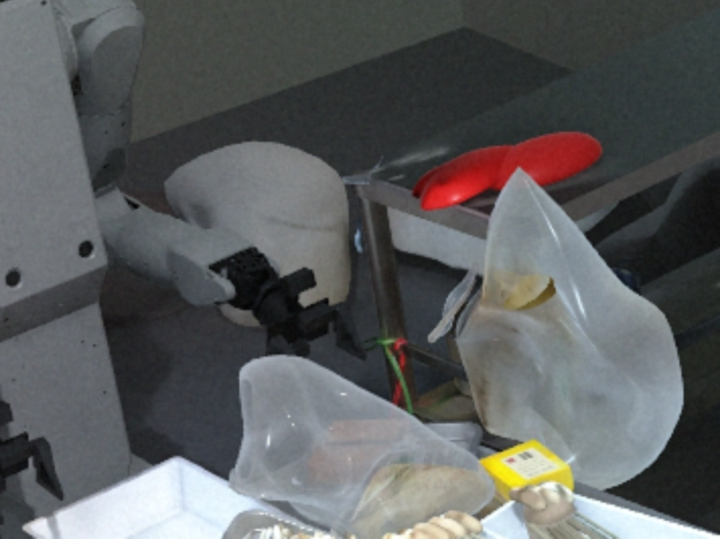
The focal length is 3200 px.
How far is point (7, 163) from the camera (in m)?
4.447
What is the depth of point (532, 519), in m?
4.092
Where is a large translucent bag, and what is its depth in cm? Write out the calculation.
Pixel: (540, 319)
Edges: (484, 278), (656, 456)
Size in pixels = √((656 − 484)² + (456 − 278)²) = 248 px
Actual size ≈ 33.6 cm
Depth = focal length × actual size / size in pixels = 3200 × 33.6 / 248 = 433.5 cm
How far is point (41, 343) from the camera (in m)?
4.619
